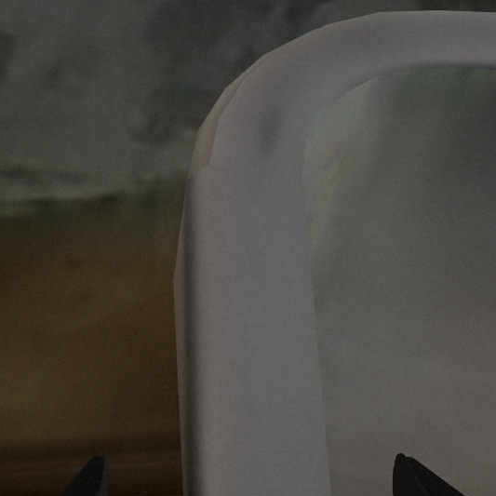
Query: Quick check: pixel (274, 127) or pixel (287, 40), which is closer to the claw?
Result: Pixel (274, 127).
